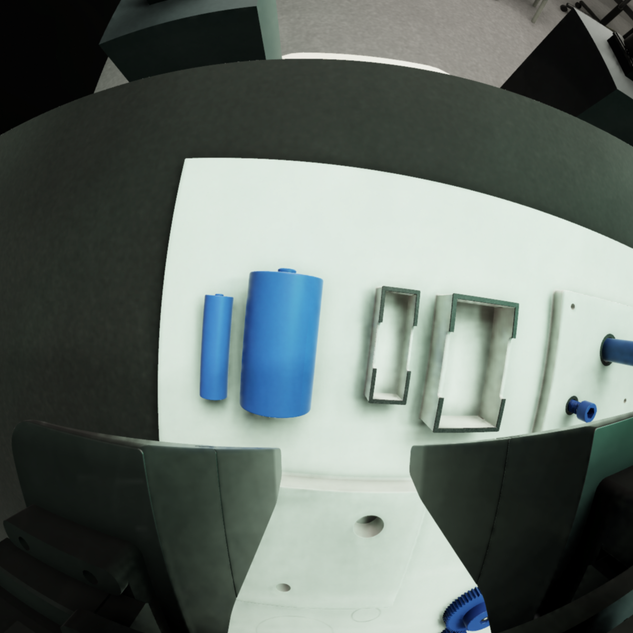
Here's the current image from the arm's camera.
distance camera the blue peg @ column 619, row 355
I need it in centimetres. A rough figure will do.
Approx. 13 cm
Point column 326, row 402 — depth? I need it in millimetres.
Approx. 156 mm
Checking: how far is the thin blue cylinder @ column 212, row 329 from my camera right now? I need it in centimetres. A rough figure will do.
Approx. 14 cm
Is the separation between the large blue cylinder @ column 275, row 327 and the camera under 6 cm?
No
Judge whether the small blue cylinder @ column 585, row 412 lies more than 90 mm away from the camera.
Yes
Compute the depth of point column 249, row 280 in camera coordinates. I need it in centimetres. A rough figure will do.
Approx. 13 cm
